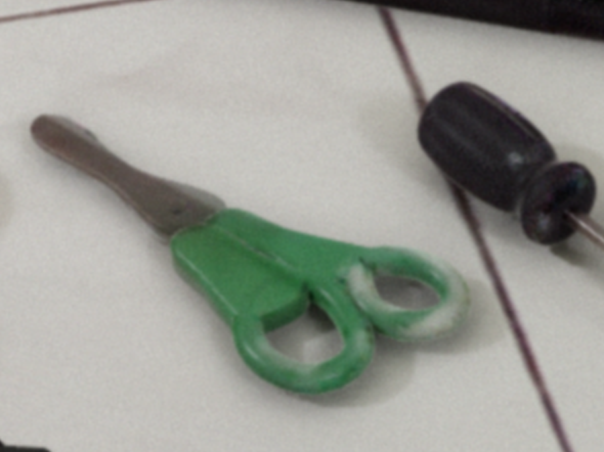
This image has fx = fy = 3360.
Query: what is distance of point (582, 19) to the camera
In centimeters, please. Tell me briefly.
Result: The camera's distance to point (582, 19) comes out to 89.1 cm.
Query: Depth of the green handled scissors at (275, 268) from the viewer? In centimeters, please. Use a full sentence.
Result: The green handled scissors at (275, 268) have a depth from the camera of 81.8 cm.
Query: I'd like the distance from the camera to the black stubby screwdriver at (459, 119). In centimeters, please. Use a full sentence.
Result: The distance from the camera to the black stubby screwdriver at (459, 119) is 83.9 cm.
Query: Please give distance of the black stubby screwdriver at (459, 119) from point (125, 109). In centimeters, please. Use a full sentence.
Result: Going straight from the black stubby screwdriver at (459, 119) to point (125, 109) covers 9.4 cm.
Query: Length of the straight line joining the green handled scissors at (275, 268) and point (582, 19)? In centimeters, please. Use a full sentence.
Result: From the green handled scissors at (275, 268) to point (582, 19) it is 12.6 cm.
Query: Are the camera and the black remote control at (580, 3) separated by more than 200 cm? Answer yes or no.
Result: no
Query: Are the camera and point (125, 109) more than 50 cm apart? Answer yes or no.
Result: yes
